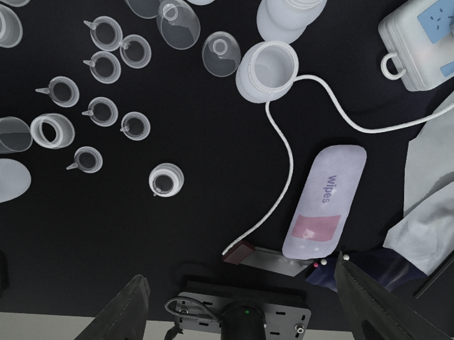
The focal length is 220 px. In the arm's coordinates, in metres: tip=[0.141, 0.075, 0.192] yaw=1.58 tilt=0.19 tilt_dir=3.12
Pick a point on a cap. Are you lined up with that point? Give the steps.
Cap: pixel (174, 21)
Where the gripper would land: (232, 158)
Error right in the picture: about -0.047 m
Error up in the picture: about 0.149 m
Picture right, in the arm's axes = (cos(yaw), sin(yaw)) = (cos(1.58), sin(1.58)) = (-0.009, 1.000)
Picture up, in the arm's axes = (-sin(yaw), cos(yaw)) = (-1.000, -0.009)
Move = error right * picture right + error up * picture up = -0.047 * (-0.009, 1.000) + 0.149 * (-1.000, -0.009) = (-0.149, -0.048) m
Target = tip + move = (0.141, 0.075) + (-0.149, -0.048) = (-0.008, 0.027) m
Distance to move = sqrt((-0.149)^2 + (-0.048)^2) = 0.157 m
Lined up (within 0.02 m)? 0.157 >= 0.02, so no
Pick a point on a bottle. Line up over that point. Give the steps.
Bottle: pixel (262, 80)
Where the gripper would land: (232, 158)
Error right in the picture: about 0.042 m
Error up in the picture: about 0.095 m
Picture right, in the arm's axes = (cos(yaw), sin(yaw)) = (cos(1.58), sin(1.58)) = (-0.009, 1.000)
Picture up, in the arm's axes = (-sin(yaw), cos(yaw)) = (-1.000, -0.009)
Move = error right * picture right + error up * picture up = 0.042 * (-0.009, 1.000) + 0.095 * (-1.000, -0.009) = (-0.095, 0.041) m
Target = tip + move = (0.141, 0.075) + (-0.095, 0.041) = (0.046, 0.116) m
Distance to move = sqrt((-0.095)^2 + 0.041^2) = 0.103 m
Already lined up (within 0.02 m)? 0.103 >= 0.02, so no
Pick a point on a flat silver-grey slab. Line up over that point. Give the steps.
Flat silver-grey slab: pixel (284, 264)
Where the gripper would land: (232, 158)
Error right in the picture: about 0.068 m
Error up in the picture: about -0.163 m
Picture right, in the arm's axes = (cos(yaw), sin(yaw)) = (cos(1.58), sin(1.58)) = (-0.009, 1.000)
Picture up, in the arm's axes = (-sin(yaw), cos(yaw)) = (-1.000, -0.009)
Move = error right * picture right + error up * picture up = 0.068 * (-0.009, 1.000) + (-0.163) * (-1.000, -0.009) = (0.162, 0.069) m
Target = tip + move = (0.141, 0.075) + (0.162, 0.069) = (0.303, 0.144) m
Distance to move = sqrt(0.162^2 + 0.069^2) = 0.176 m
Already lined up (within 0.02 m)? 0.176 >= 0.02, so no
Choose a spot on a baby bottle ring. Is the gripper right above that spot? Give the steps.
Baby bottle ring: pixel (3, 34)
Where the gripper would land: (232, 158)
Error right in the picture: about -0.238 m
Error up in the picture: about 0.158 m
Picture right, in the arm's axes = (cos(yaw), sin(yaw)) = (cos(1.58), sin(1.58)) = (-0.009, 1.000)
Picture up, in the arm's axes = (-sin(yaw), cos(yaw)) = (-1.000, -0.009)
Move = error right * picture right + error up * picture up = -0.238 * (-0.009, 1.000) + 0.158 * (-1.000, -0.009) = (-0.156, -0.239) m
Target = tip + move = (0.141, 0.075) + (-0.156, -0.239) = (-0.015, -0.164) m
Distance to move = sqrt((-0.156)^2 + (-0.239)^2) = 0.285 m
Lined up (within 0.02 m)? 0.285 >= 0.02, so no
